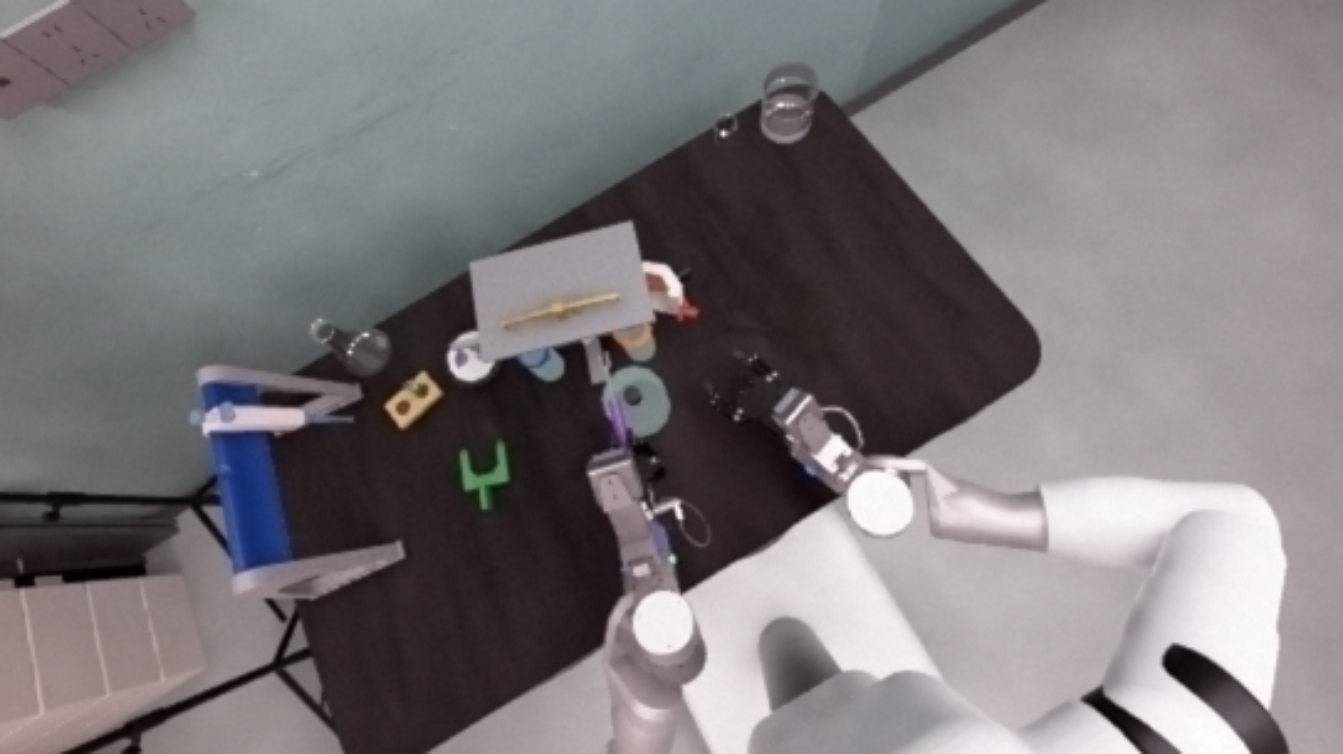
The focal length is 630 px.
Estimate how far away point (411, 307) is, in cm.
112.0
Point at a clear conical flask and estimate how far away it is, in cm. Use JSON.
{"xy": [374, 352], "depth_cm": 105.6}
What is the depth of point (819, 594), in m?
1.32
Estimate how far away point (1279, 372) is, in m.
1.55
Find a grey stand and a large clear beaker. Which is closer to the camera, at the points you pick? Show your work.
Grey stand: at (523, 288), depth: about 85.2 cm
Large clear beaker: at (795, 105), depth: about 105.4 cm
Depths: 85.2 < 105.4
Answer: grey stand
